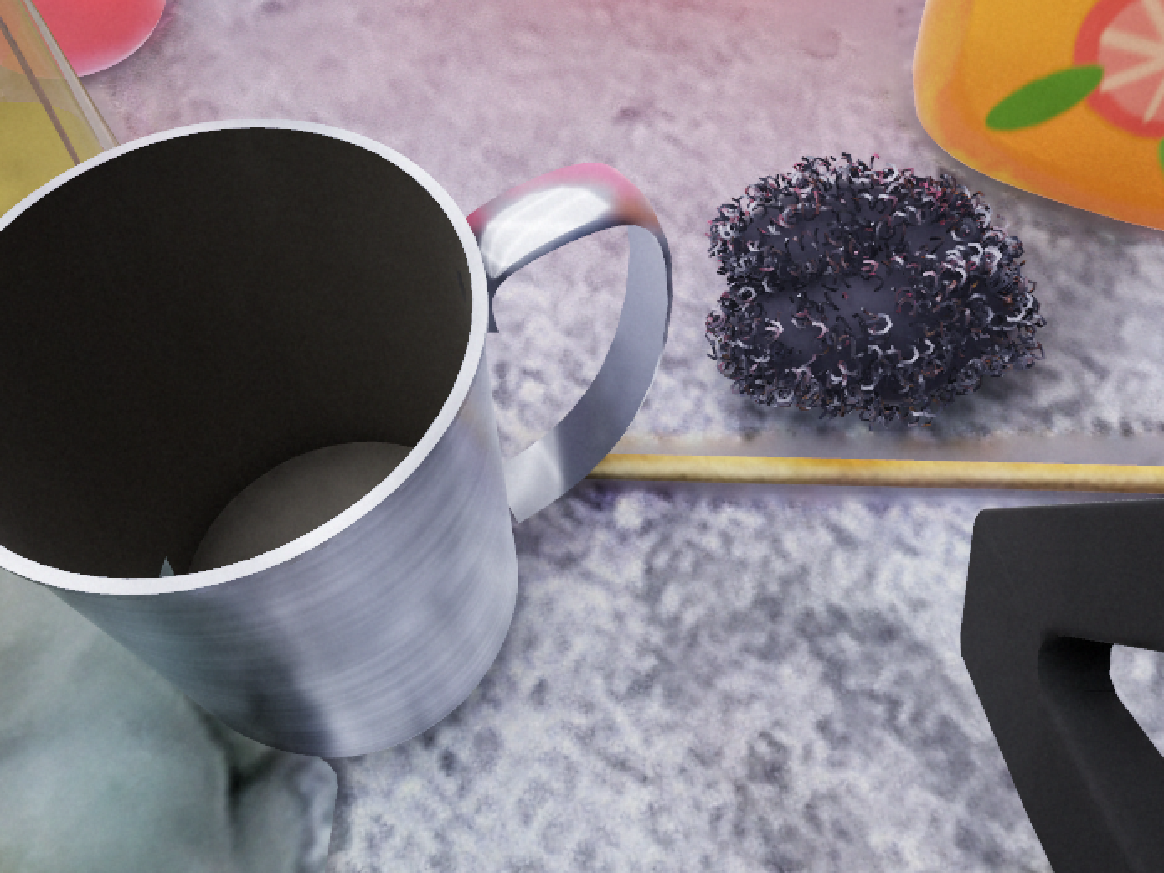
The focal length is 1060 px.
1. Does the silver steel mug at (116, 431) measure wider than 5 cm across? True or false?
true
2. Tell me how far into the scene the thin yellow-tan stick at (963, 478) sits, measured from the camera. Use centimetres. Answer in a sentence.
The distance from the camera to the thin yellow-tan stick at (963, 478) comes out to 22.4 cm.
